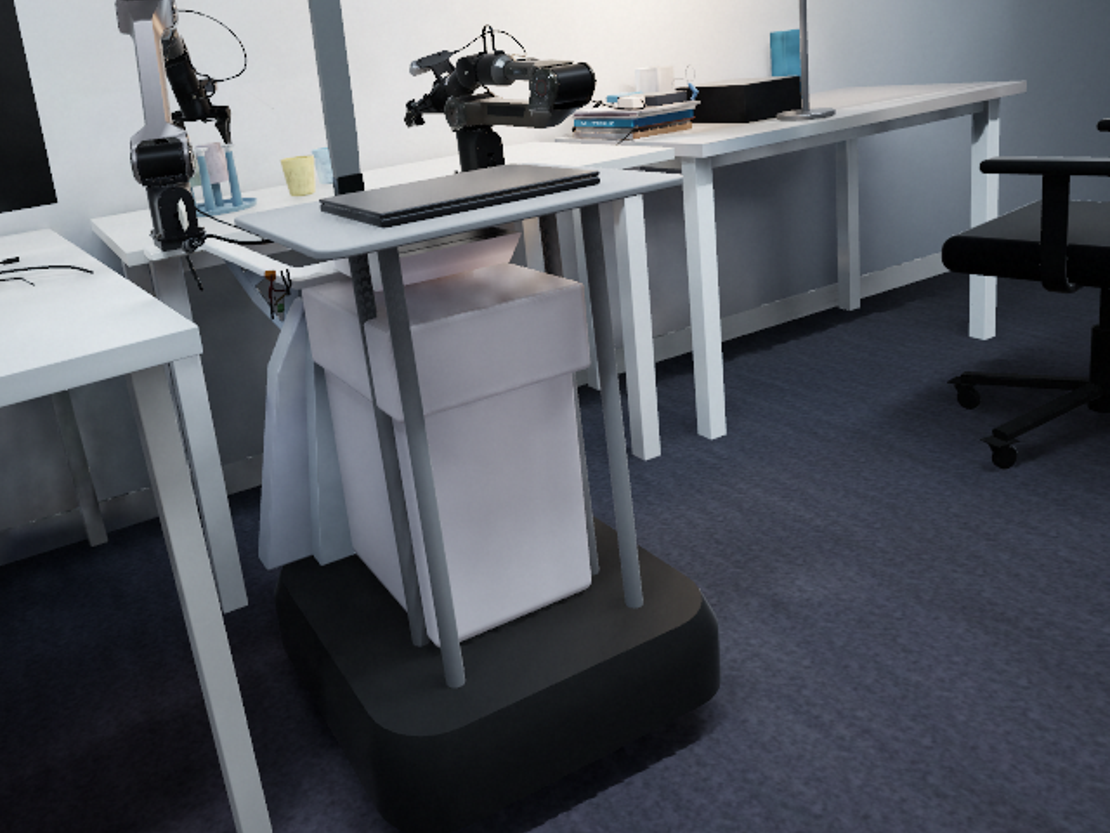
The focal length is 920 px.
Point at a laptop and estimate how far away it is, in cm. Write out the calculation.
Location: (548, 179)
Endpoints: (338, 216), (587, 170)
Apparent span = sqrt((587 - 338)^2 + (216 - 170)^2) = 253 px
Physical span: about 34.1 cm
Depth = focal length * physical span / apparent span = 920 * 34.1 / 253 = 124.0 cm
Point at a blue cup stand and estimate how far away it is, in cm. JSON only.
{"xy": [240, 202], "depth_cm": 197.4}
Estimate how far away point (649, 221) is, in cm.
282.7
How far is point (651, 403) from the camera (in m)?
2.228
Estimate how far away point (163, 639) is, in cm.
176.4
